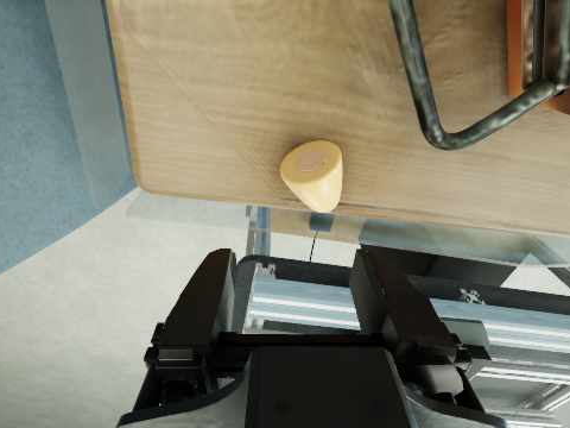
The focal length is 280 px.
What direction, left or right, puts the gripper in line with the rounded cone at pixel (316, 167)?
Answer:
Going by the photo, right.
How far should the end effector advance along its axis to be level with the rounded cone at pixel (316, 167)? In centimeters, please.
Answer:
Approx. 5.1 cm.
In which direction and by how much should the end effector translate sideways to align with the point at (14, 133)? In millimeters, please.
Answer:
Approximately 175 mm left.
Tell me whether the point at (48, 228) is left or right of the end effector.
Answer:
Left, no doubt.
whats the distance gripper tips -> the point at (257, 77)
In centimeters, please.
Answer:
About 10.5 cm straight-line.
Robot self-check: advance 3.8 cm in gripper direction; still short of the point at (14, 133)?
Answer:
yes
